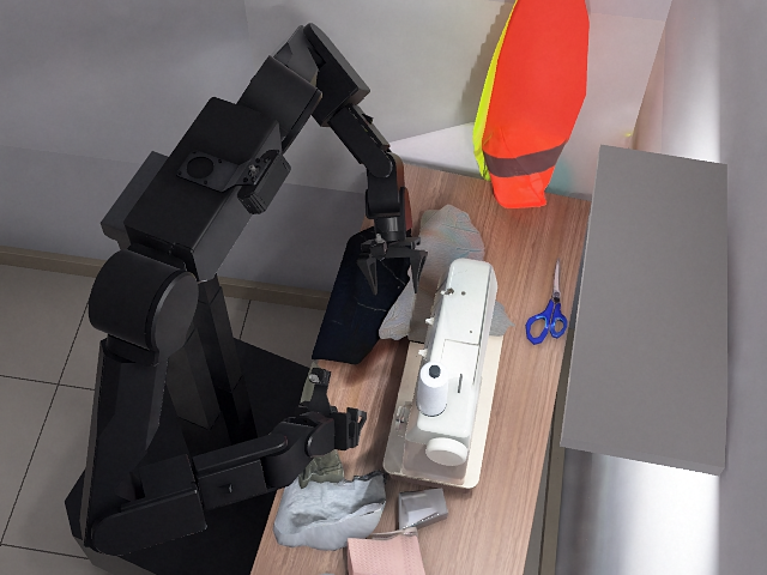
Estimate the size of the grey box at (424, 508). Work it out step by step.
True size ≈ 8.6 cm
Endpoints: (399, 511), (446, 506)
Size in pixels = √((446 - 399)² + (511 - 506)²) = 47 px
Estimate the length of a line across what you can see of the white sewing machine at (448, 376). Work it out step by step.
True size ≈ 41.2 cm
Endpoints: (428, 486), (471, 260)
Size in pixels = √((471 - 428)² + (486 - 260)²) = 230 px
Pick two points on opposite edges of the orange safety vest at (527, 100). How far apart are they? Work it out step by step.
True size ≈ 17.2 cm
Endpoints: (491, 93), (579, 111)
Size in pixels = √((579 - 491)² + (111 - 93)²) = 90 px
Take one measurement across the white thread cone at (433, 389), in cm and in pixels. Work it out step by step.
True size ≈ 4.7 cm
Endpoints: (418, 388), (448, 390)
Size in pixels = √((448 - 418)² + (390 - 388)²) = 30 px
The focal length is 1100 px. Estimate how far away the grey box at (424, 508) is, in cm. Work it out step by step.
Distance from the camera = focal length · true size / size in pixels = 1100 · 8.6 / 47 = 201.3 cm
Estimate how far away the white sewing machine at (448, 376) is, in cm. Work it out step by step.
Distance from the camera = focal length · true size / size in pixels = 1100 · 41.2 / 230 = 197.0 cm
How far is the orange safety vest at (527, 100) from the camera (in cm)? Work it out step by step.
Distance from the camera = focal length · true size / size in pixels = 1100 · 17.2 / 90 = 210.2 cm
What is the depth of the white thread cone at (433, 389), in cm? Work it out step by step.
Distance from the camera = focal length · true size / size in pixels = 1100 · 4.7 / 30 = 172.3 cm
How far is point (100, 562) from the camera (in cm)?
259.9
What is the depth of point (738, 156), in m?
1.26
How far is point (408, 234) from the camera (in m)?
2.30
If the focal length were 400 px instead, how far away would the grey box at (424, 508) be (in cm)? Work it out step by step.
Distance from the camera = focal length · true size / size in pixels = 400 · 8.6 / 47 = 73.2 cm
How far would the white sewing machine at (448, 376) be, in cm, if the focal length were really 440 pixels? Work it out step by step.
Distance from the camera = focal length · true size / size in pixels = 440 · 41.2 / 230 = 78.8 cm
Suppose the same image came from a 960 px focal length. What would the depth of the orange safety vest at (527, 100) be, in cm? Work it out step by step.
Distance from the camera = focal length · true size / size in pixels = 960 · 17.2 / 90 = 183.5 cm
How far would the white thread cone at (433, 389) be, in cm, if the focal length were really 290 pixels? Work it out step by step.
Distance from the camera = focal length · true size / size in pixels = 290 · 4.7 / 30 = 45.4 cm
